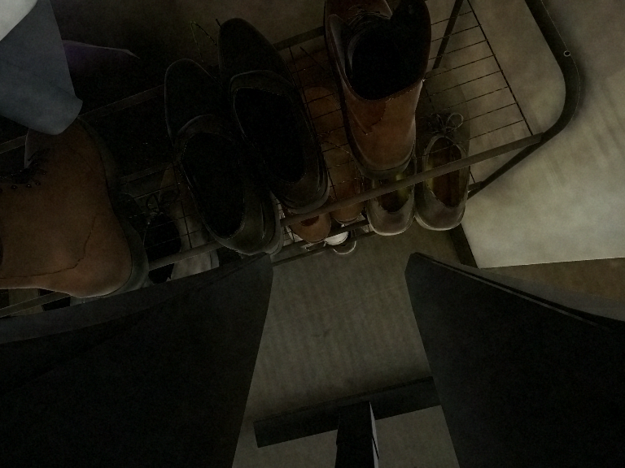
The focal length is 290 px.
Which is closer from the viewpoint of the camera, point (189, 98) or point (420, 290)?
point (420, 290)

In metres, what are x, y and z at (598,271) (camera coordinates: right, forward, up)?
(0.831, 0.799, -0.111)

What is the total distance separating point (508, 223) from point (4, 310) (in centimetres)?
86.4

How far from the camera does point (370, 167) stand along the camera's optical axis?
14.67 inches

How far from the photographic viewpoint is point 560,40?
31.8 cm

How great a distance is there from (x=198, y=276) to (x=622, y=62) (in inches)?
17.11

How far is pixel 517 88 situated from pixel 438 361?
51.4 centimetres

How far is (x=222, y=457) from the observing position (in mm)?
62

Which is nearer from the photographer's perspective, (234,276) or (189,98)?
(234,276)

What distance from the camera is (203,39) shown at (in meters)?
0.693

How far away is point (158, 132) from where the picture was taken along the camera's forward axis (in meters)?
0.701

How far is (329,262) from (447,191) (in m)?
0.466

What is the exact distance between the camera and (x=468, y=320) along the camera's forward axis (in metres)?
0.058

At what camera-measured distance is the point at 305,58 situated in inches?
32.06

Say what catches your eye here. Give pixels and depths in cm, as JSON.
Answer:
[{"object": "shoe rack", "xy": [574, 93], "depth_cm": 31.7}, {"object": "dark loafer", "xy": [271, 99], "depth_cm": 42.3}, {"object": "brown boot", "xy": [386, 65], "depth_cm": 38.9}]

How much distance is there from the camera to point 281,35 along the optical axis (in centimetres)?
73.9

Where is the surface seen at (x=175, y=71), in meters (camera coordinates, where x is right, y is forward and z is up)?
(-0.193, 0.425, 0.229)

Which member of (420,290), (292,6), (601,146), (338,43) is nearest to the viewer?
(420,290)
